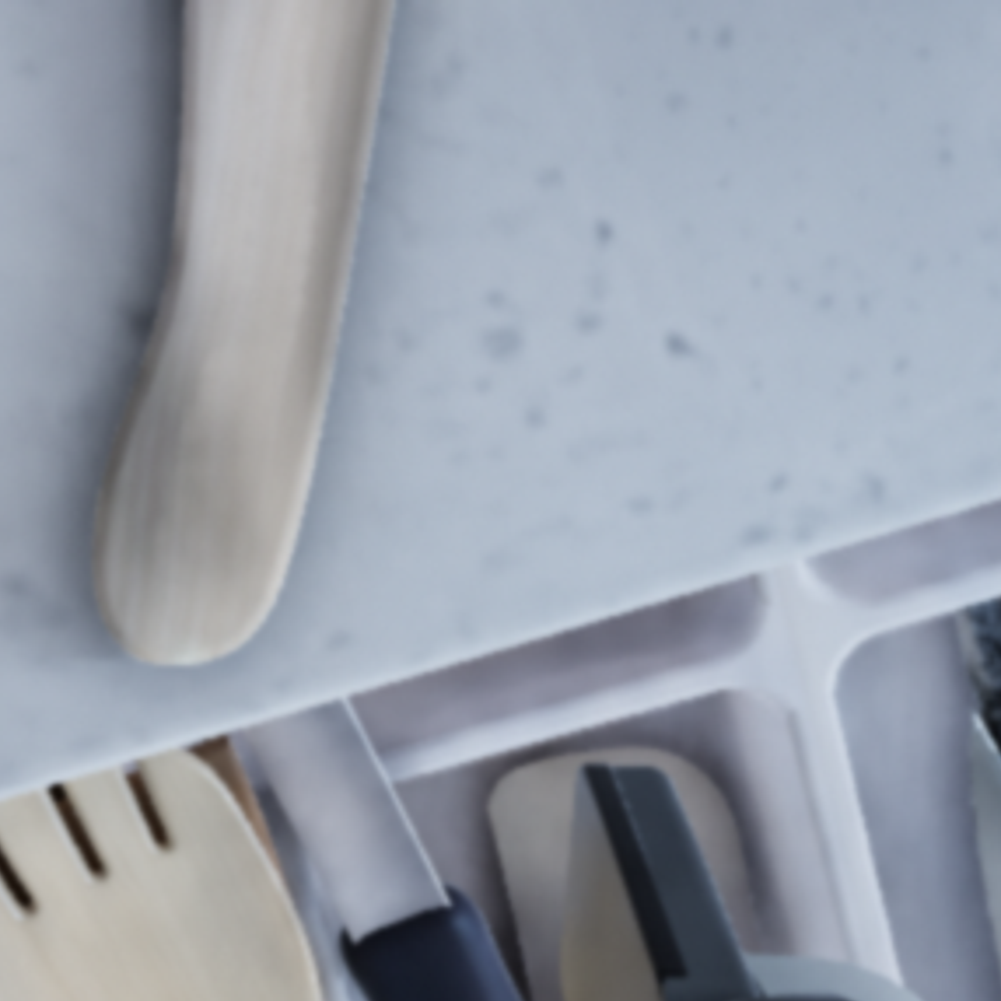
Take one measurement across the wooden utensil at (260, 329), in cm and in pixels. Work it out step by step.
Actual size ≈ 1.9 cm
Opposite edges: (158, 311), (335, 343)
Apparent size = √((335 - 158)² + (343 - 311)²) = 180 px
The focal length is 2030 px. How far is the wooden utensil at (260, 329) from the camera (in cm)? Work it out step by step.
Distance = focal length · actual size / apparent size = 2030 · 1.9 / 180 = 21.4 cm
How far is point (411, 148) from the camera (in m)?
0.22
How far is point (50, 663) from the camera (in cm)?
23.3
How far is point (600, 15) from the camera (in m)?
0.21
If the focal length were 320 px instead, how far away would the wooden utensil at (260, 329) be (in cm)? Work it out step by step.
Distance = focal length · actual size / apparent size = 320 · 1.9 / 180 = 3.4 cm
